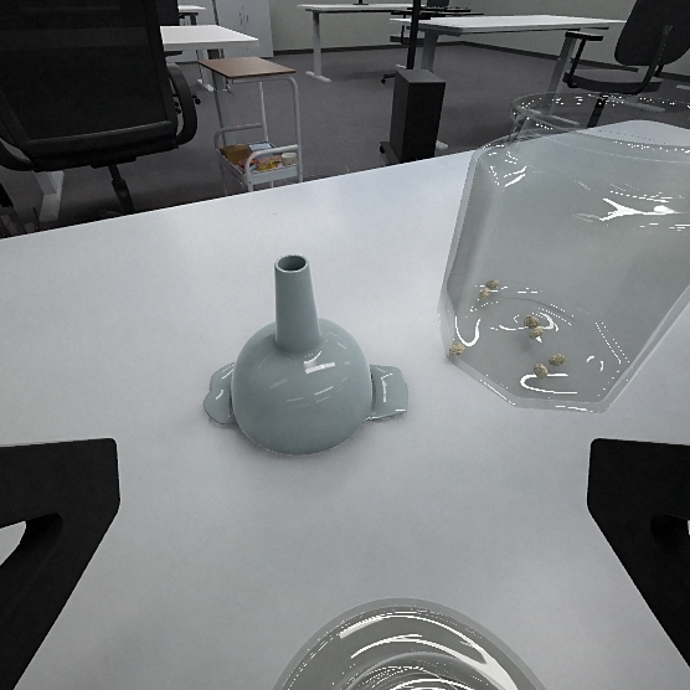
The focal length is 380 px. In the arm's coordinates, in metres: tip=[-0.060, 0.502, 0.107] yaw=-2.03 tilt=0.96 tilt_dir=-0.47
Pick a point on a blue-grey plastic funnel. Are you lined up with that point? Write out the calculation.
Blue-grey plastic funnel: at (297, 379)
Where the gripper would land, going straight down: (345, 609)
Gap right in the picture ~ -0.022 m
Gap up in the picture ~ 0.078 m
Picture right, in the arm's axes = (cos(yaw), sin(yaw)) = (cos(-2.03), sin(-2.03)) = (-0.443, -0.896)
Picture up, in the arm's axes = (-sin(yaw), cos(yaw)) = (0.896, -0.443)
Move = gap right * picture right + gap up * picture up = -0.022 * (-0.443, -0.896) + 0.078 * (0.896, -0.443) = (0.080, -0.015) m
New position = tip + move = (-0.060, 0.502) + (0.080, -0.015) = (0.020, 0.487) m
Distance to move = sqrt(0.080**2 + (-0.015)**2) = 0.081 m
Lined up (within 0.02 m)? 0.081 >= 0.02, so no
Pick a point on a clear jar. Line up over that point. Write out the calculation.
Clear jar: at (550, 256)
Where the gripper would land, going straight down: (345, 609)
Gap right in the picture ~ 0.085 m
Gap up in the picture ~ 0.099 m
Picture right, in the arm's axes = (cos(yaw), sin(yaw)) = (cos(-2.03), sin(-2.03)) = (-0.443, -0.896)
Picture up, in the arm's axes = (-sin(yaw), cos(yaw)) = (0.896, -0.443)
Move = gap right * picture right + gap up * picture up = 0.085 * (-0.443, -0.896) + 0.099 * (0.896, -0.443) = (0.051, -0.120) m
New position = tip + move = (-0.060, 0.502) + (0.051, -0.120) = (-0.009, 0.382) m
Distance to move = sqrt(0.051**2 + (-0.120)**2) = 0.130 m
Lined up before moving (within 0.02 m)? 0.130 >= 0.02, so no
